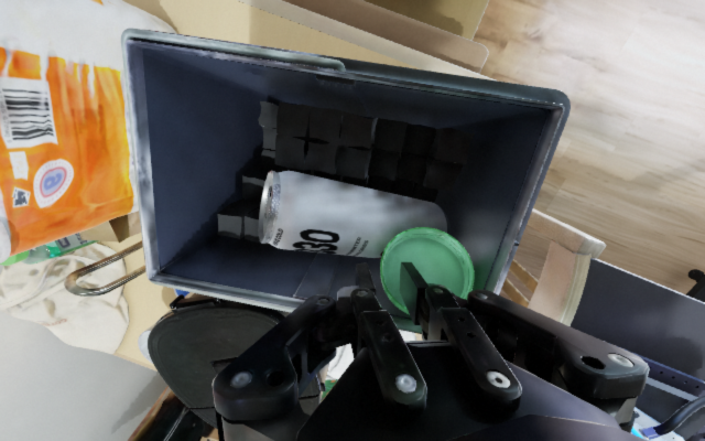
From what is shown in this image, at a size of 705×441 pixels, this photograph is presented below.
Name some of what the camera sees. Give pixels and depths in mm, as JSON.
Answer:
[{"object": "metal paper towel holder", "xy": [106, 289], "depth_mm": 267}, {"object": "white drink can", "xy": [329, 219], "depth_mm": 177}]

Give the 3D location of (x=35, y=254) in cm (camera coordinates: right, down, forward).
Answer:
(-50.0, 5.3, 43.2)

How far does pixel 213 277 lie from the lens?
190mm

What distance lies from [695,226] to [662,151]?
1.261 feet

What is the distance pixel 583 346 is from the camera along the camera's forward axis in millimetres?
92

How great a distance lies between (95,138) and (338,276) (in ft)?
1.220

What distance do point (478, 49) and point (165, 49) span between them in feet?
1.628

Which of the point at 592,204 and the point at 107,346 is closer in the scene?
the point at 107,346

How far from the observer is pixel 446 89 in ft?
0.408

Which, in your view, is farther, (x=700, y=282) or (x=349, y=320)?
(x=700, y=282)

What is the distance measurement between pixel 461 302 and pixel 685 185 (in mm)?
1670

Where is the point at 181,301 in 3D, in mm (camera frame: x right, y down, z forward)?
(-150, 71, 239)

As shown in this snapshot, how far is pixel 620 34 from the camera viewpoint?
3.287ft

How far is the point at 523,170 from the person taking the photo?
0.469ft

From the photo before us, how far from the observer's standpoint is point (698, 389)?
1.765ft

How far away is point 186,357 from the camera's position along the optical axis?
0.253m

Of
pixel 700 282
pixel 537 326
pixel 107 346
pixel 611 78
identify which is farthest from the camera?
pixel 700 282

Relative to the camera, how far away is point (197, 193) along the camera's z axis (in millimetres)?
208
